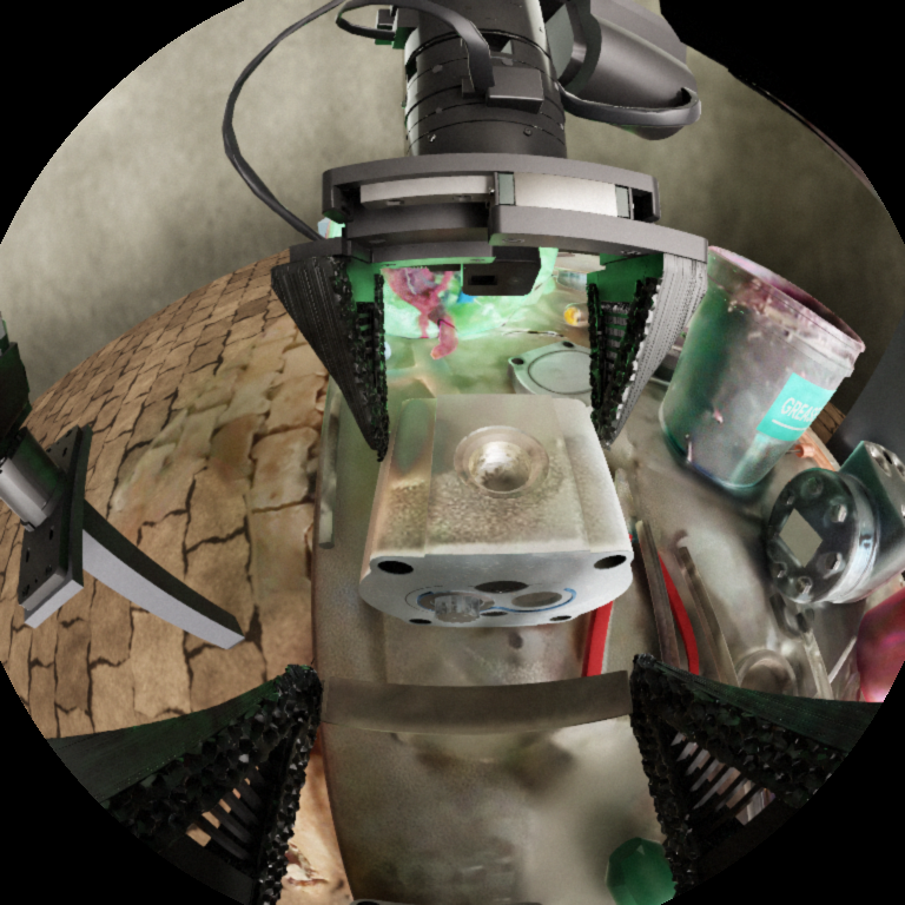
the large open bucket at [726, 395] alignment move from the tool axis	16 cm right and 9 cm up
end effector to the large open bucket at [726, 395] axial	10 cm
